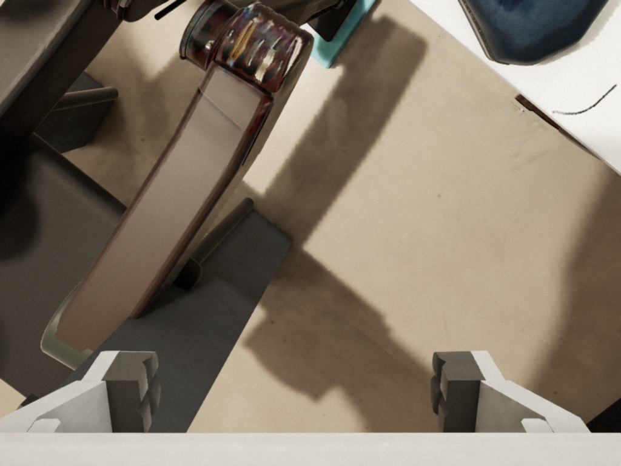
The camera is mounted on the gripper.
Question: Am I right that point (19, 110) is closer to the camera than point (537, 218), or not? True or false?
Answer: true

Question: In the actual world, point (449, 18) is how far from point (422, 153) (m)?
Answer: 0.792 m

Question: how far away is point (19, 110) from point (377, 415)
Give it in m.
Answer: 1.055 m

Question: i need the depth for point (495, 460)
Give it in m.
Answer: 0.101 m

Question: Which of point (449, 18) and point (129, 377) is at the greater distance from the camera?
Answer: point (449, 18)

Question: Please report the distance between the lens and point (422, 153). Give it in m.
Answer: 1.181 m

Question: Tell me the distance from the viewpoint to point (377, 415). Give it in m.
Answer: 1.395 m

